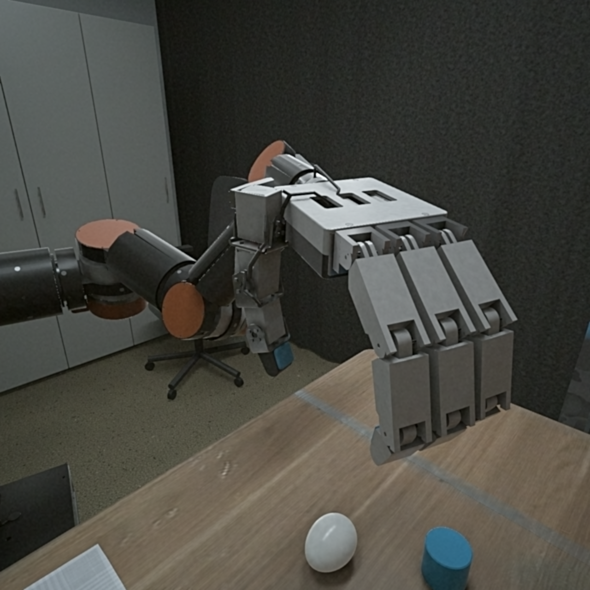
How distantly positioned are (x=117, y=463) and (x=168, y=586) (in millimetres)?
1588

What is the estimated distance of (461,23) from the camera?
158.4cm

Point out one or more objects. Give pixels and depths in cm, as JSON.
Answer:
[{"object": "white ball", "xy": [325, 542], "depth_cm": 39.1}, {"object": "blue cylinder", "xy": [447, 564], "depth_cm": 37.4}]

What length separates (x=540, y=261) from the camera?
5.333 feet

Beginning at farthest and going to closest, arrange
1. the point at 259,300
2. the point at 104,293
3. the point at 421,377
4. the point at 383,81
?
the point at 383,81
the point at 104,293
the point at 259,300
the point at 421,377

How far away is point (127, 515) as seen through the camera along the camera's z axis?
0.470m

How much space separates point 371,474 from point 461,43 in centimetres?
171.8

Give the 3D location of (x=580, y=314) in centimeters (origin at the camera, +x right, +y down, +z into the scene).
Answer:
(110.6, 7.6, 158.2)

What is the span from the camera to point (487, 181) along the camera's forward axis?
1.664 m

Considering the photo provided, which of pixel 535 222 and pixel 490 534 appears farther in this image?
pixel 535 222

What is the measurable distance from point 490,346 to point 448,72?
176.6 centimetres

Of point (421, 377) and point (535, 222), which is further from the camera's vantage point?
point (535, 222)

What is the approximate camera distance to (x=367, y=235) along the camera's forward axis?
0.887 feet

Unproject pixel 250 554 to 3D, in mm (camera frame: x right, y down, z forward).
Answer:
(-46, 271, 425)

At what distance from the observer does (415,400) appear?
0.241 metres

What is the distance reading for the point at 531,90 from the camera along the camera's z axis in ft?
4.869

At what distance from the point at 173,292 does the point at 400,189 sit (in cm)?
157.3

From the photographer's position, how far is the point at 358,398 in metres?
0.675
